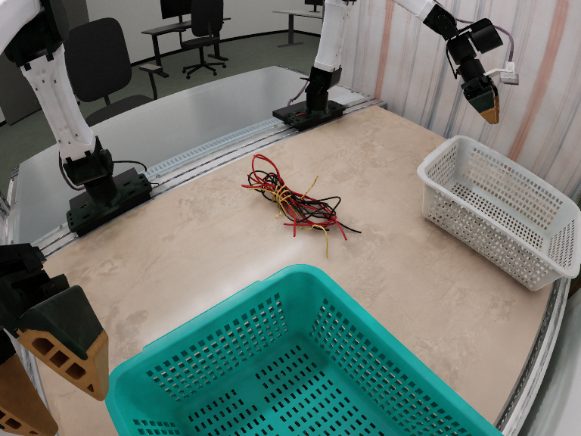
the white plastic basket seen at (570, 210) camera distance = 44 cm
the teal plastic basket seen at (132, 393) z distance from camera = 23 cm
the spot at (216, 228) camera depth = 52 cm
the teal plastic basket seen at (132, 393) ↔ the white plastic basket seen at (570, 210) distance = 81 cm
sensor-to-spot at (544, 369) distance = 32 cm
